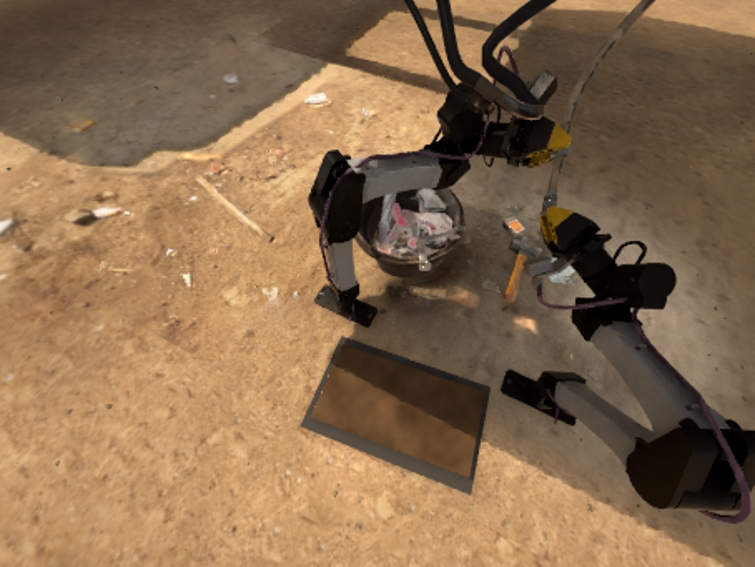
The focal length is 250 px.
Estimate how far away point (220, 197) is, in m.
0.984
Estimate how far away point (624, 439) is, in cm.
38.6
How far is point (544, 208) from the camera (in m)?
0.453
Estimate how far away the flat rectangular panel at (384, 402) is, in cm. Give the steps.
True size ~ 45.7 cm
Endpoints: (322, 378), (480, 441)
Size in the image = sqrt((480 - 322)**2 + (441 - 378)**2) = 170 px
Distance = focal length * true size / size in the image = 250 * 45.7 / 170 = 67.2 cm
